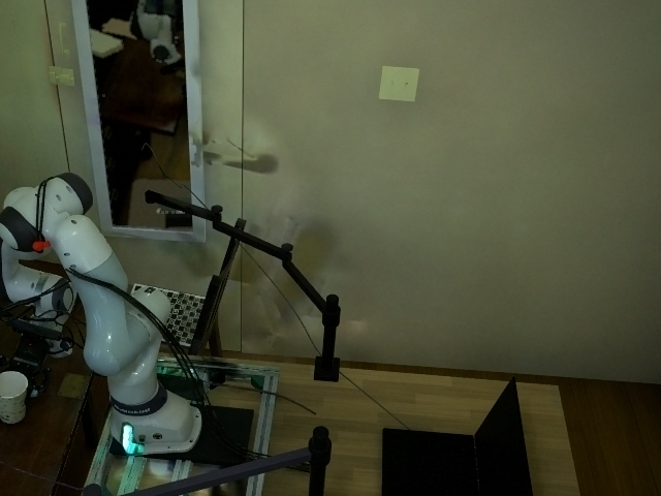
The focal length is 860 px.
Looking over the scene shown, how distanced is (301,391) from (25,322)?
745mm

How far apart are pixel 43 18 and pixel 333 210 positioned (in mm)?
1130

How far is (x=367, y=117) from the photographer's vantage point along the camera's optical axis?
2788 millimetres

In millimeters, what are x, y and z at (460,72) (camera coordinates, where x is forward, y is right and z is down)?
(2677, 406, -548)

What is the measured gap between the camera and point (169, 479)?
2.105m

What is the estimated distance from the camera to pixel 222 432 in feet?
7.130

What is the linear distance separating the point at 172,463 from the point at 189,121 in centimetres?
115.3

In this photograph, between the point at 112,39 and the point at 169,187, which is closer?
the point at 112,39

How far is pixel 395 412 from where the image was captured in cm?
231.6

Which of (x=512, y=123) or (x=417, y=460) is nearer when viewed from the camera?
(x=417, y=460)

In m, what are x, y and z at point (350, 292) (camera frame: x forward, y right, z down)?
(3.269, 0.077, 0.172)

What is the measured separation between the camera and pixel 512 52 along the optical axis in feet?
8.621

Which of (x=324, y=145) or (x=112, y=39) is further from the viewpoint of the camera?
(x=324, y=145)

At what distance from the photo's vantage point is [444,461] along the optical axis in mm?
2173

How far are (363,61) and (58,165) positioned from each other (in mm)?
1119

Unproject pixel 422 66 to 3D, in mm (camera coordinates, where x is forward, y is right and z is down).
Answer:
(2669, 288, -565)

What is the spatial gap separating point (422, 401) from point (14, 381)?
1070mm

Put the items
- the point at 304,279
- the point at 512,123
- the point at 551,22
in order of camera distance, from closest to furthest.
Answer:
1. the point at 304,279
2. the point at 551,22
3. the point at 512,123

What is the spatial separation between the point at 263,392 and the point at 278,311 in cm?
106.7

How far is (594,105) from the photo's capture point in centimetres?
273.3

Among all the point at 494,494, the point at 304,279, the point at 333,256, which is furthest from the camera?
the point at 333,256

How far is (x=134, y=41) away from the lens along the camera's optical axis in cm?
263.0

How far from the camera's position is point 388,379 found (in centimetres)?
241.0
